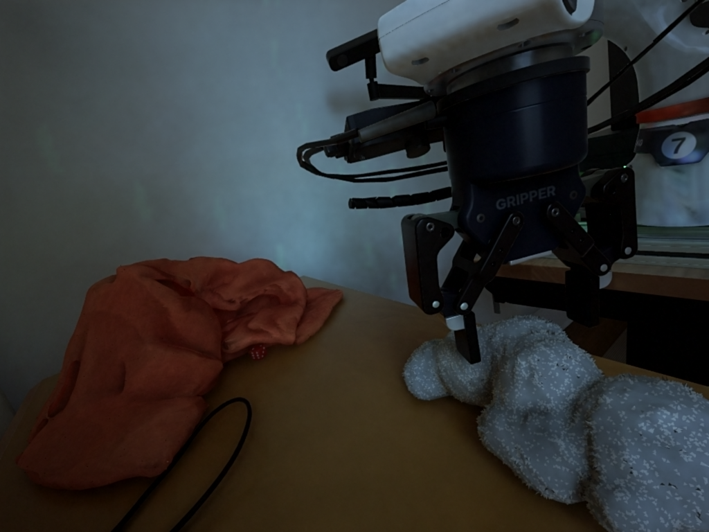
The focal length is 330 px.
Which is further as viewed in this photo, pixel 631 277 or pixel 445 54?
pixel 631 277

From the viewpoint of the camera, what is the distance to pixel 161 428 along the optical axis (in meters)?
0.284

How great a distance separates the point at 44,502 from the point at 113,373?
0.340ft

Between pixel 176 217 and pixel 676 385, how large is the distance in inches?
28.46

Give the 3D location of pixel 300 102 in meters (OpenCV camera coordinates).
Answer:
(-0.128, -0.385, 0.765)

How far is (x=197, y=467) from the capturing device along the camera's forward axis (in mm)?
262

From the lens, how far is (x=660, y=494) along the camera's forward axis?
13.3 cm

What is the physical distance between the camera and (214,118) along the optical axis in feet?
2.187

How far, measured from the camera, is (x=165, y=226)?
638 mm

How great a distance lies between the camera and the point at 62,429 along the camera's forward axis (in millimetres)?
299

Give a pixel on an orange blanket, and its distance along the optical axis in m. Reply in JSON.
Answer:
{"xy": [147, 338], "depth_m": 0.332}

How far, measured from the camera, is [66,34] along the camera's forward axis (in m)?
0.530

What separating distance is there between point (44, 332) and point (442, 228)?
2.293ft

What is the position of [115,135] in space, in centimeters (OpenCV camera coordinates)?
(-42.5, -23.3, 58.0)

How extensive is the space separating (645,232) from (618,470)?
22.08 inches

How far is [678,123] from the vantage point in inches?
17.13

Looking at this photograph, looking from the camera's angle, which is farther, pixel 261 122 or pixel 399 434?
pixel 261 122

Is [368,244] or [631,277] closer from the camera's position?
[631,277]
